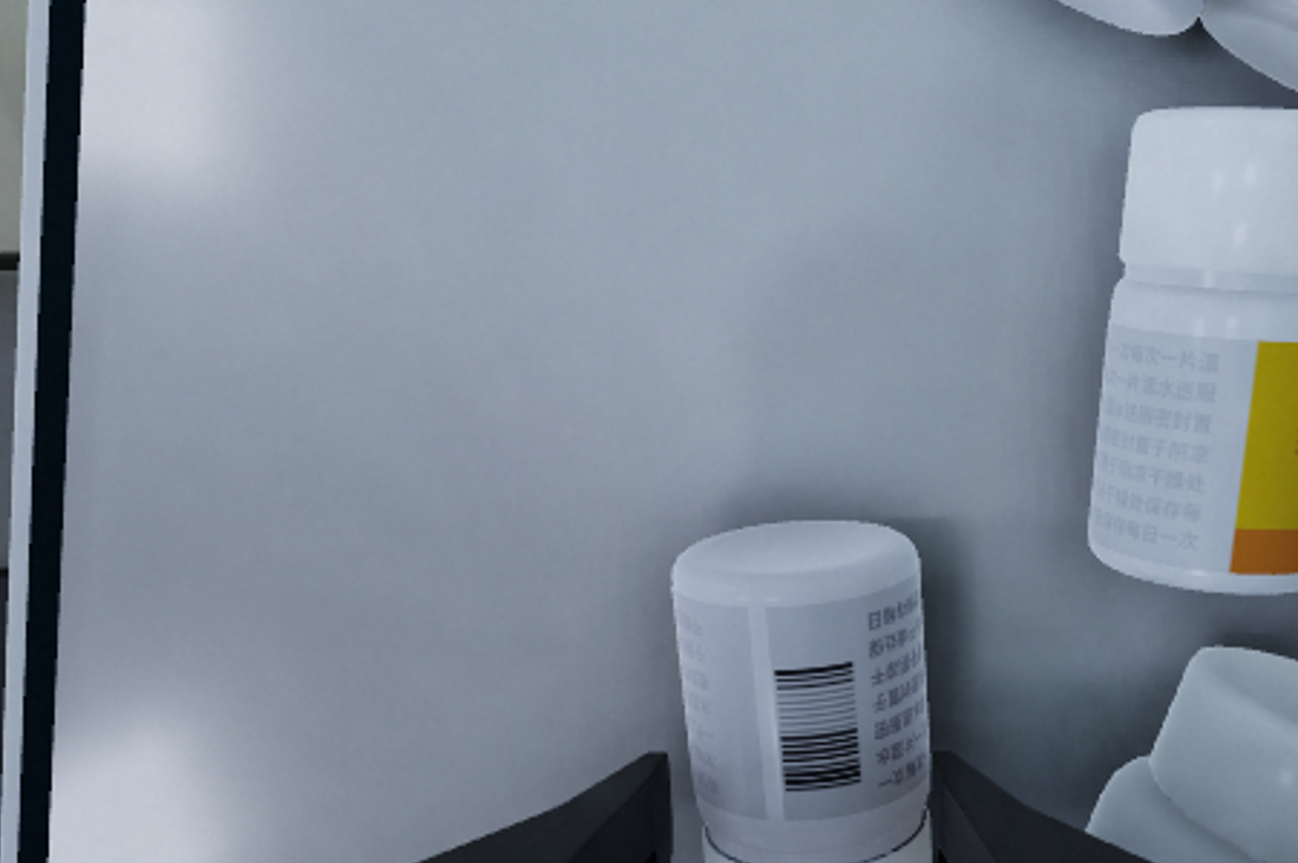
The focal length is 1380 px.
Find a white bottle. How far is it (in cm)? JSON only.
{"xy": [821, 760], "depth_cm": 16.0}
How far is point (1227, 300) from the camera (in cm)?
15.1
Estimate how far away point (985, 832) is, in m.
0.136
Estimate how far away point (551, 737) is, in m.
0.190
